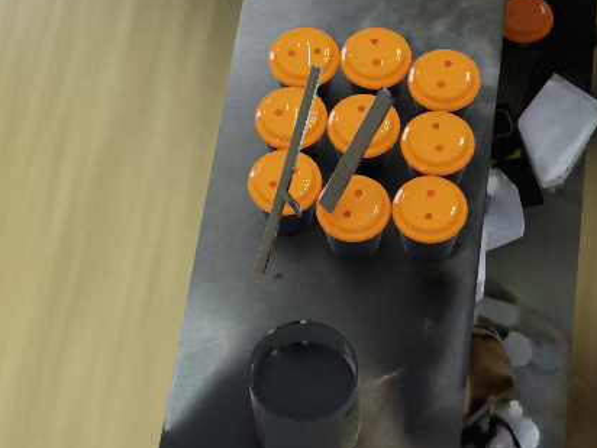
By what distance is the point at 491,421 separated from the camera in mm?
2419

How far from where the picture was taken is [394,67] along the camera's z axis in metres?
2.209

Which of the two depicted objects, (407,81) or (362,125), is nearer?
(362,125)

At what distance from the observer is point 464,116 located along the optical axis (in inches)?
88.30

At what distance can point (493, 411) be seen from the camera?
242.5cm

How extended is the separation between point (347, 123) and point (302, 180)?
9.7 centimetres

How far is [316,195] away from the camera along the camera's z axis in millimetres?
2137

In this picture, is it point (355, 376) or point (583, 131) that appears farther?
point (583, 131)

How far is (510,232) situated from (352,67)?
0.455m

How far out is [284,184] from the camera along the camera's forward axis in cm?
199.4

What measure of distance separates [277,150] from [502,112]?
0.575m

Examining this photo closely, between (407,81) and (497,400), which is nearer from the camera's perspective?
(407,81)

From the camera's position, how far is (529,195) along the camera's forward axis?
2586 millimetres

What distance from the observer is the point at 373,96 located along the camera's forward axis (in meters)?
2.200

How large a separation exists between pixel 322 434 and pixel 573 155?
2.677 feet

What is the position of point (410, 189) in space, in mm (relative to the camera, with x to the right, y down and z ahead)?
(135, -42, 2124)

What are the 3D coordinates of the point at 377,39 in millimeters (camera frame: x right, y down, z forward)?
(100, -232, 2231)
